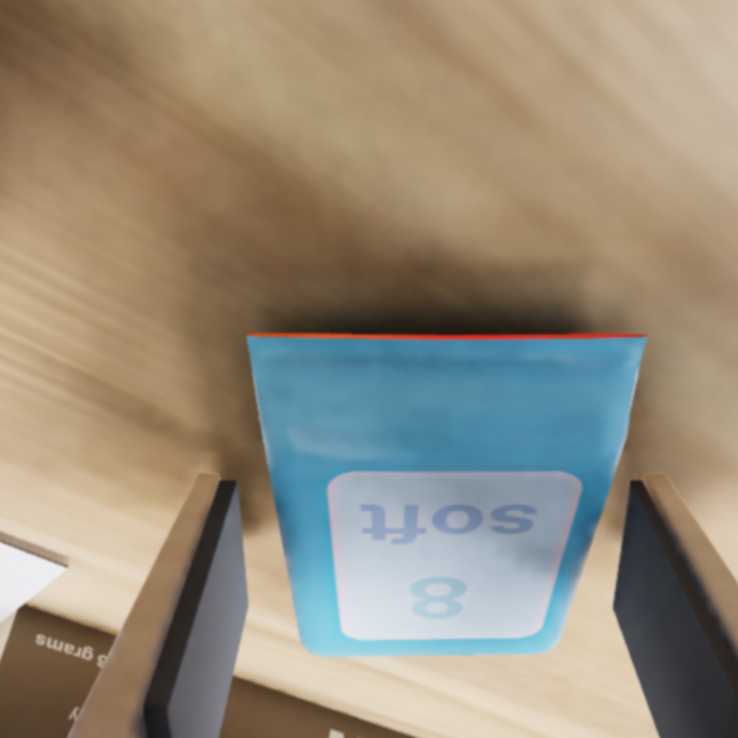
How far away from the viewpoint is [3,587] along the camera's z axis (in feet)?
0.609

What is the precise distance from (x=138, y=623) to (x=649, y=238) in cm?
8.7

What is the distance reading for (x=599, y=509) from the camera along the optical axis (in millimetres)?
131

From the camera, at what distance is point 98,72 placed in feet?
0.331

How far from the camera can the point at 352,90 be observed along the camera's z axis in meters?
0.102

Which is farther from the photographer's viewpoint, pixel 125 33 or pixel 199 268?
pixel 199 268

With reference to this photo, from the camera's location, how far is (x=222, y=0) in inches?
3.71

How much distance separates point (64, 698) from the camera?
188 mm

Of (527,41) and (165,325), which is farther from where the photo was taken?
(165,325)

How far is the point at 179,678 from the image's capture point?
4.19 inches

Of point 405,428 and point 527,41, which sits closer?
point 527,41

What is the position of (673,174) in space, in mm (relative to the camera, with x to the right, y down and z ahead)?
(40, -25, 109)

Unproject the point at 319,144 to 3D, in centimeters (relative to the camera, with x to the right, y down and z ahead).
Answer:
(-0.6, -2.8, 10.7)

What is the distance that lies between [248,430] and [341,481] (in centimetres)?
3.1

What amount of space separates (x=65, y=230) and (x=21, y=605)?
0.370ft

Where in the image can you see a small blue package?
[424, 442]

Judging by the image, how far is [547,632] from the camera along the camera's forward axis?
161 millimetres

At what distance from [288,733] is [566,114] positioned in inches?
7.10
